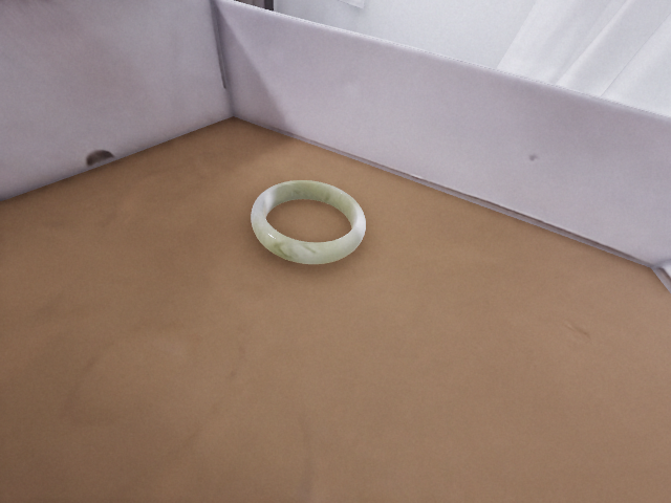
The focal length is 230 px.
How much more depth does the jade bangle located at <273, 198> have than point <210, 433>? Report lengths in cm. Leave out the unit.
8.4
Need to know how much deeper point <548, 220> is than point <324, 393>. Report lengths in cm. Leave out the unit.
11.9
Tell which is farther away: point <101, 146> or point <91, 364>.
point <101, 146>
Judging by depth only, is point <668, 128> nearer to the viewer than point <350, 417>? Yes or no?
no
